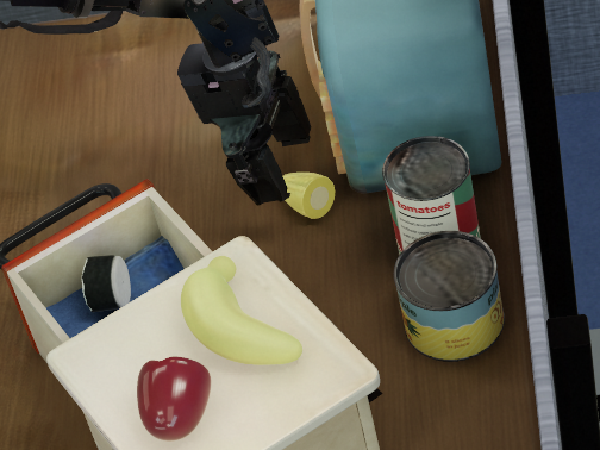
| spatial distance the spot at <367, 379> to the banana at pixel <237, 329> | 0.3 ft |
| camera-to-drawer at pixel <58, 270> distance | 4.6 ft |
| the banana at pixel <237, 329> depth from viewpoint | 4.1 ft |
| the red toy at pixel <172, 417> depth value | 4.0 ft |
| camera-to-spot at <163, 217> distance | 4.6 ft |
